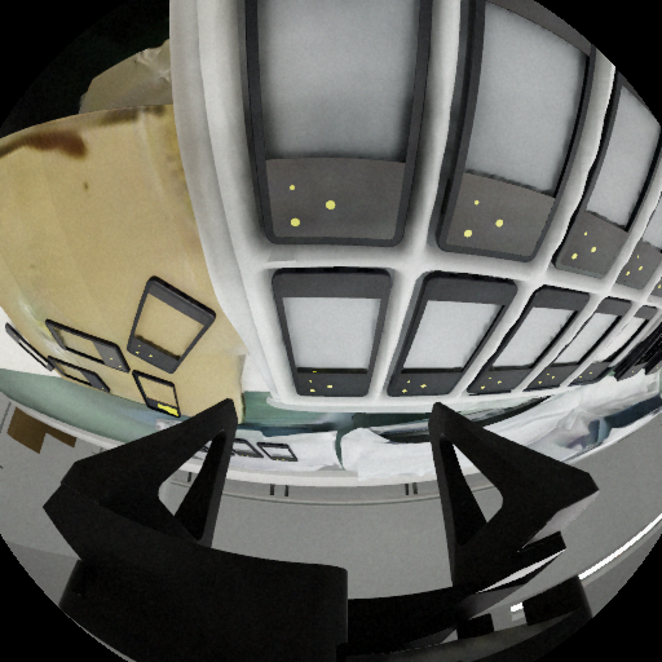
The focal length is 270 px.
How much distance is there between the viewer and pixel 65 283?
19.8cm

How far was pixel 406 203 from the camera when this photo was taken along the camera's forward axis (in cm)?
12.0

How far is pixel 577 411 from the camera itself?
0.430 metres

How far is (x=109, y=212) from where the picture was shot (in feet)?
0.481

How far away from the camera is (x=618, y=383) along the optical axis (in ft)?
1.317

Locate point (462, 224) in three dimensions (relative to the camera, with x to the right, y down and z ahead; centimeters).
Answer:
(7.1, -5.8, 12.6)

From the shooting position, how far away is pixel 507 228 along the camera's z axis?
123mm

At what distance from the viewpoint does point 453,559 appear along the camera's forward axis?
0.222 feet

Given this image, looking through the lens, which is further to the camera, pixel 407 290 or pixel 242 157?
pixel 407 290

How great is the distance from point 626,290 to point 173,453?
34.9 centimetres

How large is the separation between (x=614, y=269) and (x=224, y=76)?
288 mm

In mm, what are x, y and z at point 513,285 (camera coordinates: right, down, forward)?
(128, -32, 155)

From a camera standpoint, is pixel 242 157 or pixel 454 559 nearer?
pixel 454 559

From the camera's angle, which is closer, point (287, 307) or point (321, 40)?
point (321, 40)

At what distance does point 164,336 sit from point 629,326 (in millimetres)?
579

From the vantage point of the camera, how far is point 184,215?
0.158 metres

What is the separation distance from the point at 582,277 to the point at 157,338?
428mm
